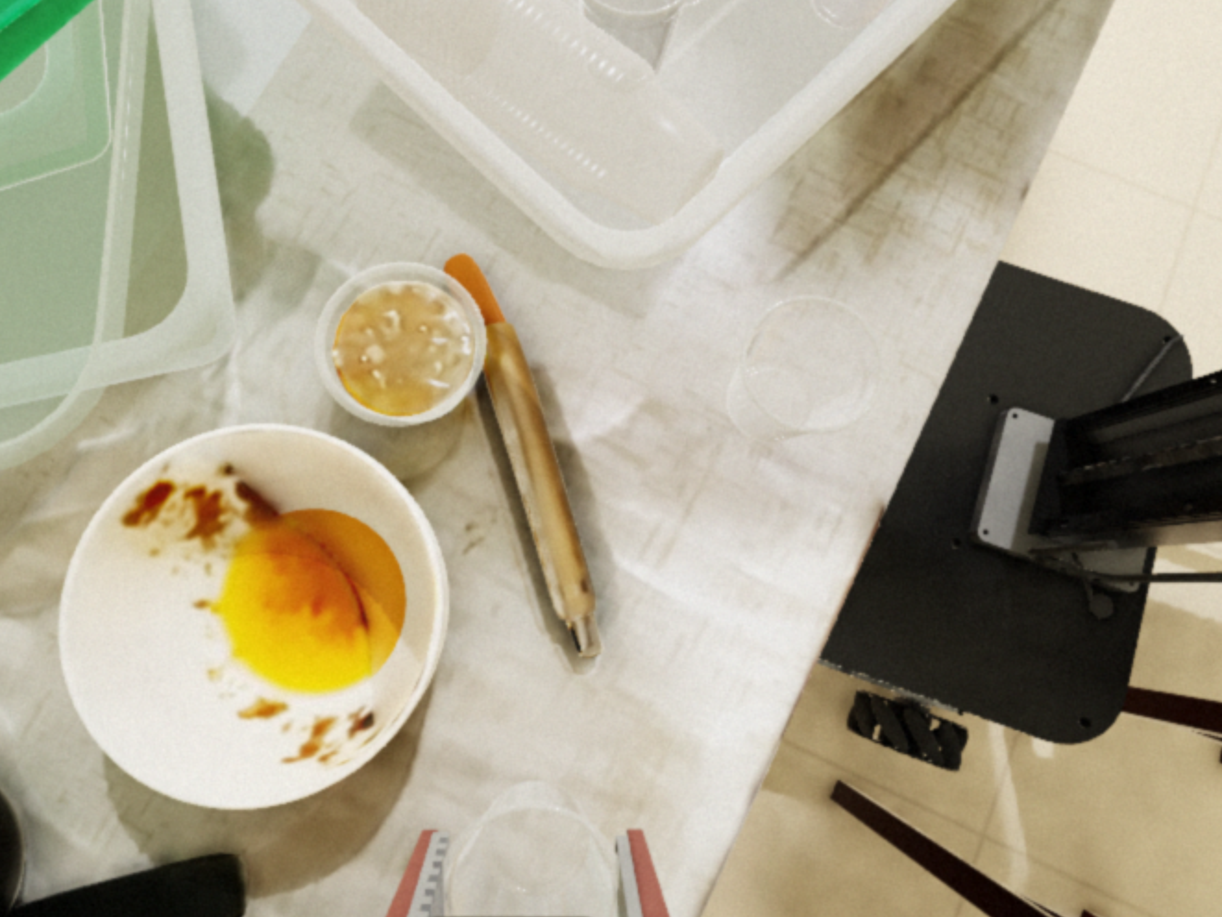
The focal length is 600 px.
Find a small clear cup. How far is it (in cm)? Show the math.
Pixel: (413, 365)
Endpoints: (314, 344), (486, 344)
Apparent span = 486 - 314 = 172 px
Real span ~ 5.7 cm
Depth = focal length * real span / apparent span = 600 * 5.7 / 172 = 19.9 cm
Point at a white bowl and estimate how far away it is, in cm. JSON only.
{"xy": [211, 551], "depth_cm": 19.9}
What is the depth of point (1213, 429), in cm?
54.3
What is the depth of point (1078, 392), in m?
0.735
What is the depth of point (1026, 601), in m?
0.697
